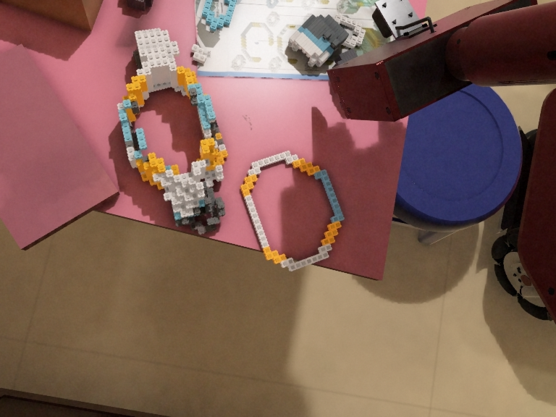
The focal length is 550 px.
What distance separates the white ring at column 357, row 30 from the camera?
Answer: 0.569 m.
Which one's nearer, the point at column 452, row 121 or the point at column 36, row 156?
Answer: The point at column 36, row 156.
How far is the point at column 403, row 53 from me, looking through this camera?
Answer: 0.372 m.
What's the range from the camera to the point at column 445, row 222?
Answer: 0.901 m.
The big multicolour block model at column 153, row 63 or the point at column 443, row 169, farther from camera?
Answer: The point at column 443, row 169.
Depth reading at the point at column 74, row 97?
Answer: 0.512 m.
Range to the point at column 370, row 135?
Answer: 0.563 m.
